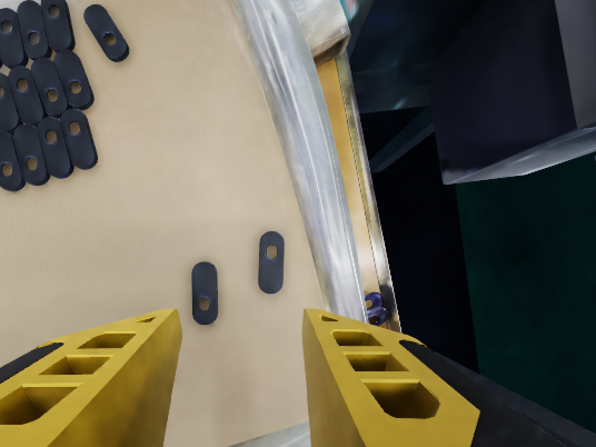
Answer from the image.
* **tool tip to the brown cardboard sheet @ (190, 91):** 8.0 in.
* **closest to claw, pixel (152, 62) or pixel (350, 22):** Pixel (152, 62).
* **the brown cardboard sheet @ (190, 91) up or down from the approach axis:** Up.
